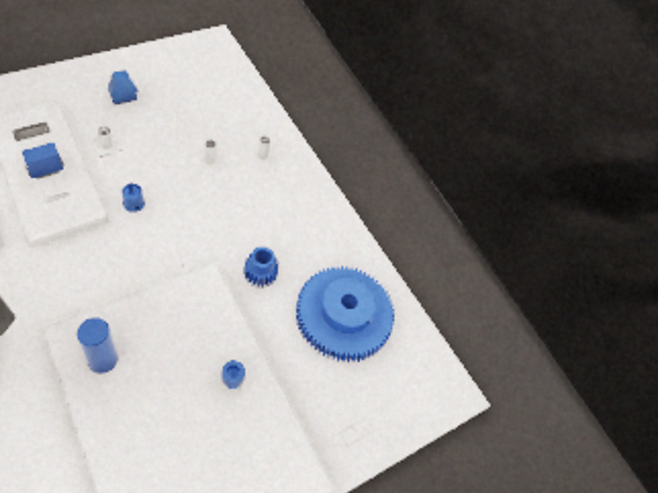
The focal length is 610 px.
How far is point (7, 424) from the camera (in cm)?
32.4
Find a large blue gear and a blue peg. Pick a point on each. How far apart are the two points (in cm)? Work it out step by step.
Large blue gear: at (354, 322), depth ≈ 36.6 cm
Blue peg: at (99, 332), depth ≈ 31.0 cm
Gap across the image ≈ 13.5 cm
Depth gap = 36.6 - 31.0 = 5.6 cm
Straight-line distance = √(gap across the image² + depth gap²) = √(13.5² + 5.6²) = 14.6 cm
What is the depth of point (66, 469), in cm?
31.5
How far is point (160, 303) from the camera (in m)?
0.36
